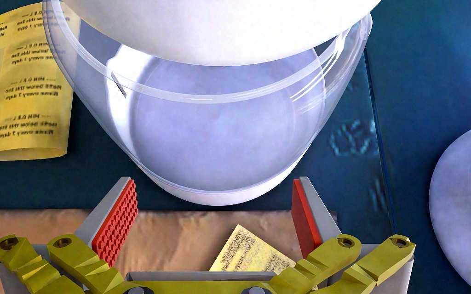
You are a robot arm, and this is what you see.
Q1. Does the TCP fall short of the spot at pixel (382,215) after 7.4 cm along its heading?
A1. yes

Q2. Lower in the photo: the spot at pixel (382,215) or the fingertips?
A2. the spot at pixel (382,215)

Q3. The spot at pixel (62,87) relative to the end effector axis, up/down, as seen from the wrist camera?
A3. 2.7 cm up

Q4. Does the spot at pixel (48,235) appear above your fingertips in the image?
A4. no

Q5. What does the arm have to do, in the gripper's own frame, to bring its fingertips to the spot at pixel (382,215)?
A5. 14.6 cm right; 8.3 cm down; 10.0 cm forward

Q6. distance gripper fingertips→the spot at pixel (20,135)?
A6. approx. 20.5 cm

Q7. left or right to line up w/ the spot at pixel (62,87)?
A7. left

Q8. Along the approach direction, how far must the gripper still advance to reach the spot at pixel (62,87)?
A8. approx. 14.1 cm

